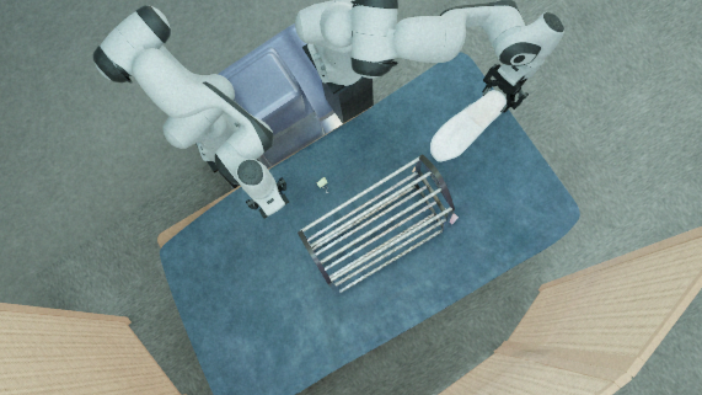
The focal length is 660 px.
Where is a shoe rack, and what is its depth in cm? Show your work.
Location: (440, 185)
Edges: (316, 265), (446, 185)
Size in the image = √((446 − 316)² + (265 − 185)²) = 153 px
Actual size ≈ 42.2 cm
Depth = focal length × actual size / size in the image = 660 × 42.2 / 153 = 182.0 cm
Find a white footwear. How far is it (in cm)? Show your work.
Location: (445, 138)
Edges: (434, 158), (499, 92)
Size in the image = √((499 − 434)² + (158 − 92)²) = 93 px
Actual size ≈ 29.1 cm
Depth = focal length × actual size / size in the image = 660 × 29.1 / 93 = 206.5 cm
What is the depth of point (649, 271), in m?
1.542
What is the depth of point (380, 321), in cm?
219.8
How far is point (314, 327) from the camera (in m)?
2.220
